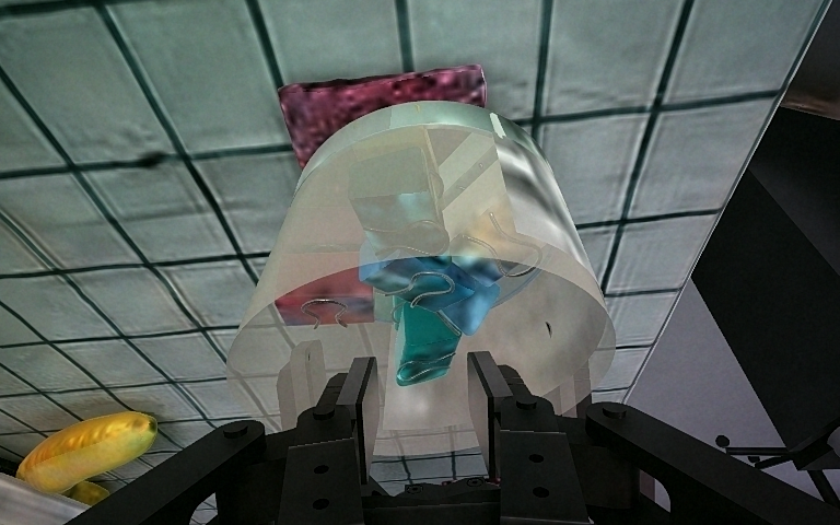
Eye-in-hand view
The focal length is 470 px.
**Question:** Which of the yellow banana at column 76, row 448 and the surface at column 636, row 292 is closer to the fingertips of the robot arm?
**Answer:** the surface at column 636, row 292

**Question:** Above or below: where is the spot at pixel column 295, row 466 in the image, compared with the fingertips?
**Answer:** below

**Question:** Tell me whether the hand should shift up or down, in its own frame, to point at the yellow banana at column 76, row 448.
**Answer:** down

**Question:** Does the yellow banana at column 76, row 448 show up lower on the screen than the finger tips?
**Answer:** yes

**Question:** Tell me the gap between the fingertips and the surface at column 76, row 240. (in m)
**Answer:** 0.146 m

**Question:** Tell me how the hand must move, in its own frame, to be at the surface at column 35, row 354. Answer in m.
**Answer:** left 0.196 m, down 0.020 m, forward 0.091 m

